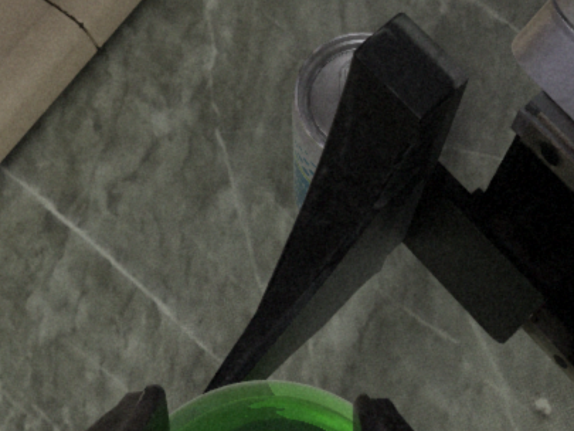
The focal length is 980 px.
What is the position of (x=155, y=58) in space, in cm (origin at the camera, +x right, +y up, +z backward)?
(-6.9, 8.2, -51.3)

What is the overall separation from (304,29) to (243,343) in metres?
0.306

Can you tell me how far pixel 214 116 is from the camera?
0.504 m

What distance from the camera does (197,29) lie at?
517mm

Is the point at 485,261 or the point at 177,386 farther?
the point at 177,386

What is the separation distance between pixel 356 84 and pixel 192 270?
11.63 inches

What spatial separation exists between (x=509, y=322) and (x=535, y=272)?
0.030m

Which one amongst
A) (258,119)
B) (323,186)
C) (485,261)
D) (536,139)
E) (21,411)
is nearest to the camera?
(536,139)

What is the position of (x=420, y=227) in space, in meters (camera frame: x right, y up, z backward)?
(0.036, -0.003, -0.265)

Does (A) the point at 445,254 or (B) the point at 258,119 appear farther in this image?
(B) the point at 258,119

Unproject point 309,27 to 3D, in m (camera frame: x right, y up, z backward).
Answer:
(0.012, 0.099, -0.517)

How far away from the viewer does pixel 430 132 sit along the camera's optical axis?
202 mm

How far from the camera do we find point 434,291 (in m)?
0.478

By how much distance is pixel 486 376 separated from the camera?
1.531ft

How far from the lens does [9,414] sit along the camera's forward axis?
46.5 cm

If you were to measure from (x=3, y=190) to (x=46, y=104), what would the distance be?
0.159ft

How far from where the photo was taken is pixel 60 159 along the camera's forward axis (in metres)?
0.499

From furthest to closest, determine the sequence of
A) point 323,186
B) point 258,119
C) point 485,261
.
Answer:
point 258,119 → point 485,261 → point 323,186

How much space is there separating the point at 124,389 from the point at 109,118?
13.8cm

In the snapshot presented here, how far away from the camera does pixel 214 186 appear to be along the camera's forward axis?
49.4 centimetres

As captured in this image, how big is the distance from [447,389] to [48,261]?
0.203 m

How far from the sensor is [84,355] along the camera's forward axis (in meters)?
0.472
